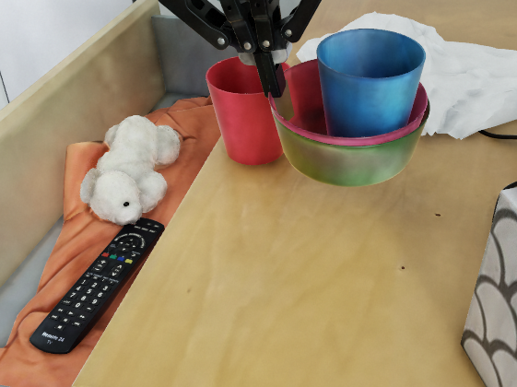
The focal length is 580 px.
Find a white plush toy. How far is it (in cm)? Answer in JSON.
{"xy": [108, 192], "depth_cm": 73.2}
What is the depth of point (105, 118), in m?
0.922
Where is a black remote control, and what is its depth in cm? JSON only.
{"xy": [84, 309], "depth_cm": 65.5}
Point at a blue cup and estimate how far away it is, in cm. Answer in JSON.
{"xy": [379, 73], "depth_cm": 45.6}
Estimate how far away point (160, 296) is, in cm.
41.9
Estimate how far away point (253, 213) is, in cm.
49.3
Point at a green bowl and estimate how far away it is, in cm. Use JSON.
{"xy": [319, 159], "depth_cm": 41.1}
